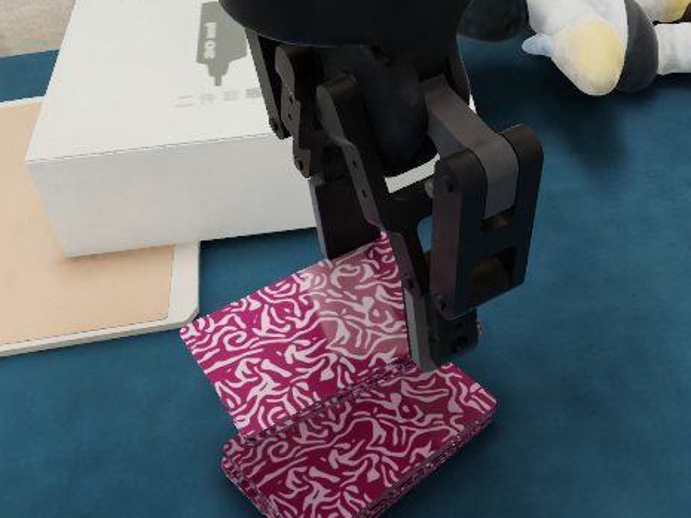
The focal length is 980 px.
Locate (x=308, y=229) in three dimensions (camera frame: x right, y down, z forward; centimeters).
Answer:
(-1.8, -1.4, 46.9)

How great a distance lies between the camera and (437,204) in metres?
0.25

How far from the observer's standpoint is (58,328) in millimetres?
434

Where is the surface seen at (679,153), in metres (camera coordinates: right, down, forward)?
(0.163, -0.051, 0.472)

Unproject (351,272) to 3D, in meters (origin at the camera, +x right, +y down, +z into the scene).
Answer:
(0.002, 0.005, 0.354)

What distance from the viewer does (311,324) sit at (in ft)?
1.11

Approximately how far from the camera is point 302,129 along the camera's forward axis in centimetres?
30.8

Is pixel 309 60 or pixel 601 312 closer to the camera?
pixel 309 60

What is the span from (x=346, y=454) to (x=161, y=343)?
0.11m

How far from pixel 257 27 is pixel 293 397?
0.12 meters

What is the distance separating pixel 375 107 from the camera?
25.9 centimetres

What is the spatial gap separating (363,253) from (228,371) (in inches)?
2.73

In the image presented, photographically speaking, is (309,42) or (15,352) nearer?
(309,42)

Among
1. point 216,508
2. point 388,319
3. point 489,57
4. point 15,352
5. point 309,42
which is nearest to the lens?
point 309,42

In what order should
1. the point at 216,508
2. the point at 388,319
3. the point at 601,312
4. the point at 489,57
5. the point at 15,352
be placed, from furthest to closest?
the point at 489,57 → the point at 15,352 → the point at 601,312 → the point at 216,508 → the point at 388,319

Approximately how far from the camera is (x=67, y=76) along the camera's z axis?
48.0 centimetres

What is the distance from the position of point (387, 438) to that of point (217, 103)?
18.0 centimetres

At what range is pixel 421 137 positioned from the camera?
25.3 centimetres

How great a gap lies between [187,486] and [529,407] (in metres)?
0.13

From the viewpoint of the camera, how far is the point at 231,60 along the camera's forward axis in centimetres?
47.6

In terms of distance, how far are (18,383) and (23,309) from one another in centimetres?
4.1

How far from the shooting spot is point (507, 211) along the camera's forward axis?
0.25 m
